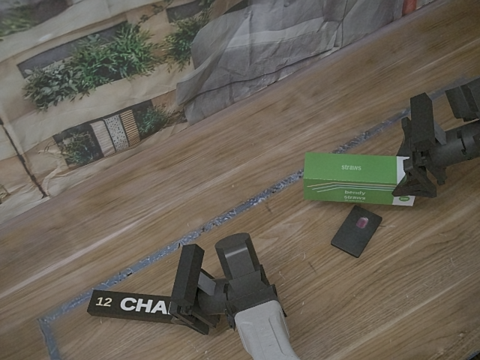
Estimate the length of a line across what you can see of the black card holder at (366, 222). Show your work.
Actual span ≈ 6.2 cm
Edge pixels: (343, 222), (370, 239)
Apparent span = sqrt((370 - 343)^2 + (239 - 222)^2) = 32 px
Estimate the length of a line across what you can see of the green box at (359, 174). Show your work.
Actual span ≈ 9.1 cm
Edge pixels: (358, 202), (361, 154)
Apparent span = sqrt((361 - 358)^2 + (202 - 154)^2) = 48 px
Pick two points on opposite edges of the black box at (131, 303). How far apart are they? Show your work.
Actual span ≈ 4.6 cm
Edge pixels: (130, 319), (132, 293)
Apparent span = sqrt((132 - 130)^2 + (319 - 293)^2) = 26 px
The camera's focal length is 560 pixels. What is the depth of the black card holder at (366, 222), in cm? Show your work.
Distance = focal length * actual span / apparent span = 560 * 6.2 / 32 = 108.5 cm
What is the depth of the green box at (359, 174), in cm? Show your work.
Distance = focal length * actual span / apparent span = 560 * 9.1 / 48 = 106.2 cm
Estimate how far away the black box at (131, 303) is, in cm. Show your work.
Distance = focal length * actual span / apparent span = 560 * 4.6 / 26 = 99.1 cm
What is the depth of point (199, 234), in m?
1.145
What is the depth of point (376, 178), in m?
0.983
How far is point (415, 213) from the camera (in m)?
1.100
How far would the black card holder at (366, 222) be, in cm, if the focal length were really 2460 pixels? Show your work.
Distance = focal length * actual span / apparent span = 2460 * 6.2 / 32 = 476.6 cm
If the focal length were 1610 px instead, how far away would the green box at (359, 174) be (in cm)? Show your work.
Distance = focal length * actual span / apparent span = 1610 * 9.1 / 48 = 305.2 cm
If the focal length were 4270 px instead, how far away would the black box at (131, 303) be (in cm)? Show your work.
Distance = focal length * actual span / apparent span = 4270 * 4.6 / 26 = 755.5 cm
